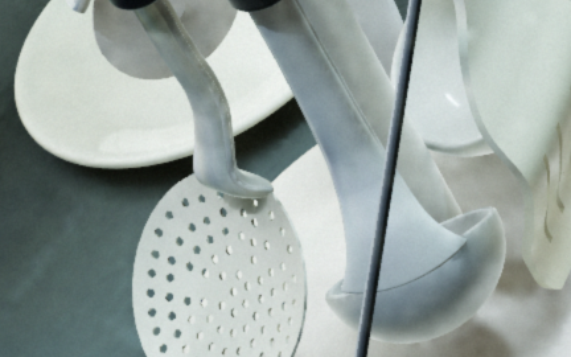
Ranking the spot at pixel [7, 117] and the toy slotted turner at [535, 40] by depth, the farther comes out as the spot at pixel [7, 117].
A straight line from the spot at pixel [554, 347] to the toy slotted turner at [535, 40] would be 71 millimetres long.
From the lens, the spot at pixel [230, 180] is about 855 millimetres away.
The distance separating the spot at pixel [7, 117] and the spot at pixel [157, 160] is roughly 70 millimetres.
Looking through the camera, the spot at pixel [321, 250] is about 921 millimetres away.
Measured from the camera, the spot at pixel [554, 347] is 868 millimetres away.
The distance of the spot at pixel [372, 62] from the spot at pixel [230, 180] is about 41 millimetres.
